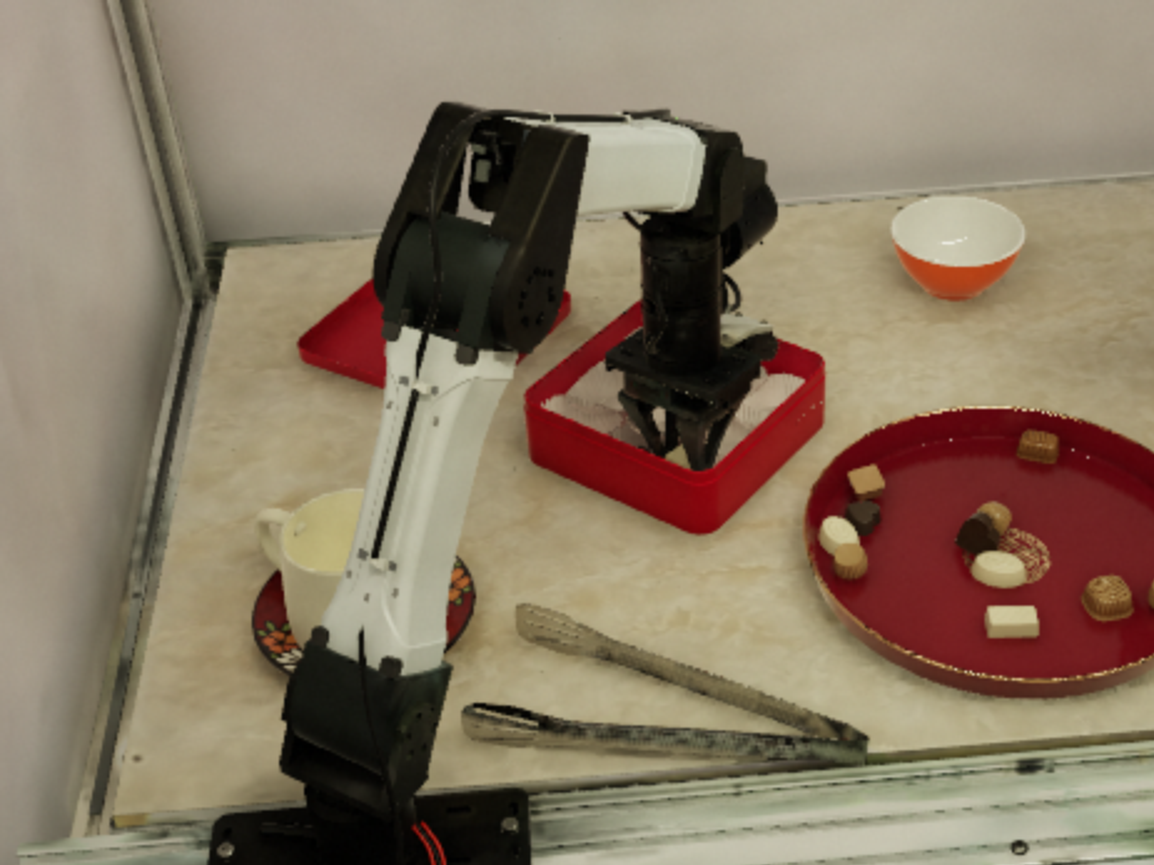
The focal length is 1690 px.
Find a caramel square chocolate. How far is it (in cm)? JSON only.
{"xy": [1112, 602], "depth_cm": 118.3}
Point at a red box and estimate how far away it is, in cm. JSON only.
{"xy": [549, 430], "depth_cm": 131.8}
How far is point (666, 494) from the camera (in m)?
1.274
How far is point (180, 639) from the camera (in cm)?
121.9
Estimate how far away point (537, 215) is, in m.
0.919
